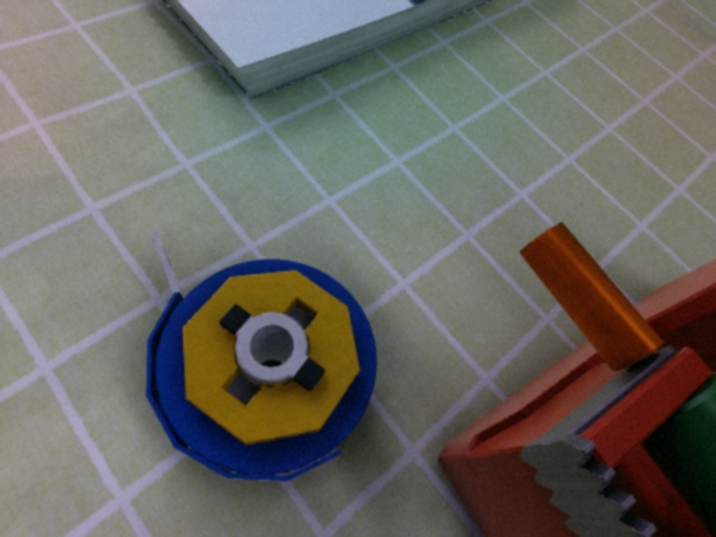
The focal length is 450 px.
The pin at column 575, row 295 is less than 0.2m from camera, true? Yes or no? Answer: Yes
The cap at column 337, row 348 is less than 0.067m from camera, true? Yes or no? Answer: No
The hub at column 276, row 336 is less than 0.058m from camera, true? Yes or no? Answer: No
The cutter at column 560, row 444 is less than 0.058m from camera, true? Yes or no? Answer: No
Point column 589, row 509 is less than 0.13m from camera, true? Yes or no? Answer: Yes
Point column 292, row 438 is less than 0.07m from camera, true? Yes or no? Answer: No
